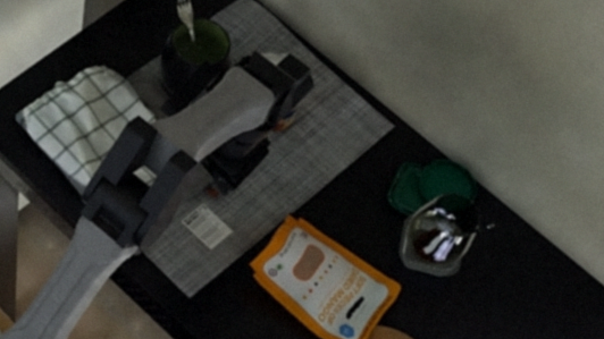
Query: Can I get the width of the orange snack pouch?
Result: 0.6 feet
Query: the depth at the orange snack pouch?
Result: 5.8 feet
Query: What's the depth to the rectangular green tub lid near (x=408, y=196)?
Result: 6.2 feet
